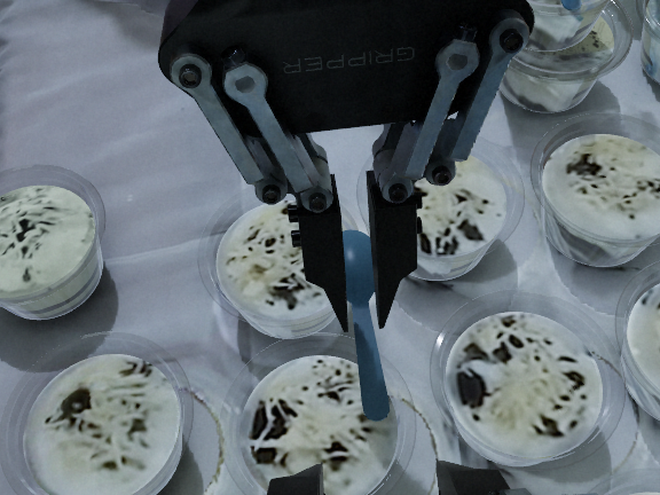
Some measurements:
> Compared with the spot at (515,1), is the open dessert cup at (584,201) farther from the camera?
Yep
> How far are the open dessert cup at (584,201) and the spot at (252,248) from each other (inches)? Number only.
6.2
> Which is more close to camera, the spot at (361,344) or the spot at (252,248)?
spot at (361,344)
